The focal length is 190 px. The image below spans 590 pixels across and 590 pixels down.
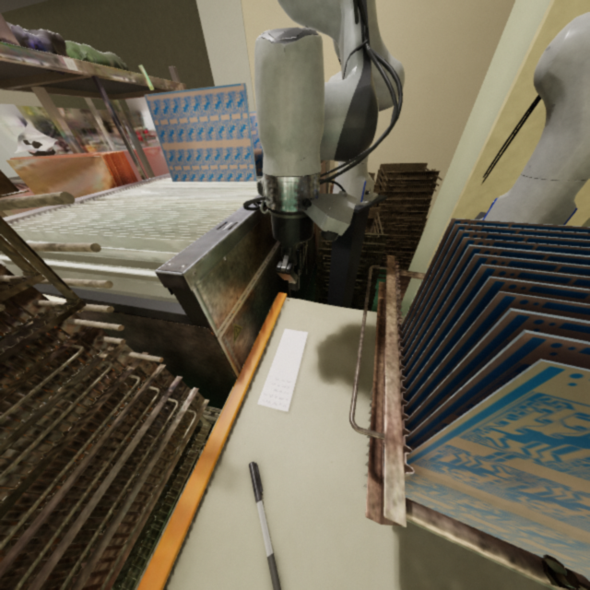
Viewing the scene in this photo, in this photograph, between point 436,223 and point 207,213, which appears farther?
point 436,223

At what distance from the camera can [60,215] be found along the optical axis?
2.227 feet

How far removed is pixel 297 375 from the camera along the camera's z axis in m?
0.469

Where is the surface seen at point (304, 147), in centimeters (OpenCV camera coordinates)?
(1.2, -18.8, 24.7)

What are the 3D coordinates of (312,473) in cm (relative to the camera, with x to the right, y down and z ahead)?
(3.0, 31.0, 33.6)

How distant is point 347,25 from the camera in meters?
0.279

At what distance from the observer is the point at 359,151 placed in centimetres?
31.3

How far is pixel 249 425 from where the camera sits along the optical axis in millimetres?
395

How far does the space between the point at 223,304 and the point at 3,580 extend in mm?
465

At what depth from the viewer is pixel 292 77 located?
20.4 centimetres

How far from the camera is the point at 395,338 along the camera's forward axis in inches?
10.61

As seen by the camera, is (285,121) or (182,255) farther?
(182,255)

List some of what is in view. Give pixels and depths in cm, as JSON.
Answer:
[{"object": "orange side rail", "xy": [174, 541], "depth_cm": 27.9}, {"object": "rusty metal rack", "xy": [379, 508], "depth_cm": 20.2}, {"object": "white paper sheet", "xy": [286, 372], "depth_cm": 47.4}, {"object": "blue patterned panel", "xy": [191, 135], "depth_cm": 91.2}]

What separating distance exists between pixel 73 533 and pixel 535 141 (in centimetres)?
178.9

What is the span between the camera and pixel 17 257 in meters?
0.251

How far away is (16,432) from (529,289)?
606 mm

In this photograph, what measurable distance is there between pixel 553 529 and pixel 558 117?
26.64 inches
